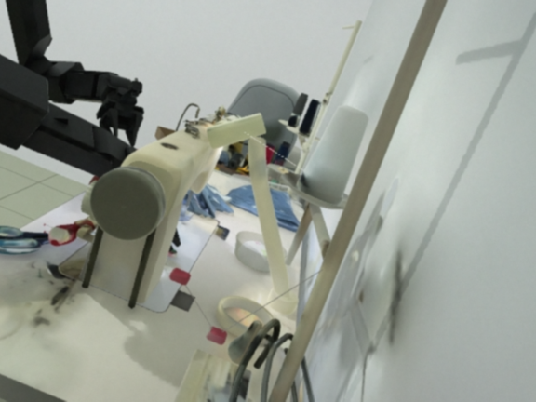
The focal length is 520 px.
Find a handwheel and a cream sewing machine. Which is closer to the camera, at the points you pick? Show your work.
Handwheel: at (128, 197), depth ≈ 66.9 cm
Cream sewing machine: at (195, 154), depth ≈ 83.2 cm
Comparison: 66.9 < 83.2
Closer: handwheel
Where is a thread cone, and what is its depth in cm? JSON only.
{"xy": [300, 108], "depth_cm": 178.1}
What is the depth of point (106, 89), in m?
1.29
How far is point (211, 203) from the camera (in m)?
1.26
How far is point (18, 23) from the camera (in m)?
1.32
